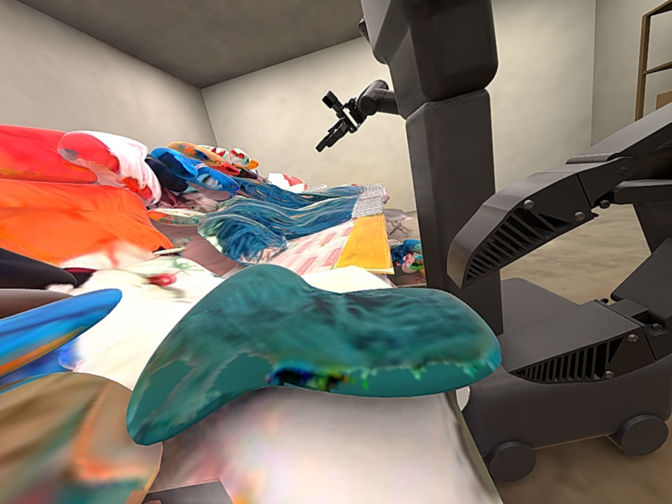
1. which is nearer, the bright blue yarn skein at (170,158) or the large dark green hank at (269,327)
large dark green hank
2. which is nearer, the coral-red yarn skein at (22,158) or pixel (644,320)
pixel (644,320)
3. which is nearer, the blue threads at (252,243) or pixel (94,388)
pixel (94,388)
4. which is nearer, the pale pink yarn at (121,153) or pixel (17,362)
pixel (17,362)
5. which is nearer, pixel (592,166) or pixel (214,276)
pixel (592,166)
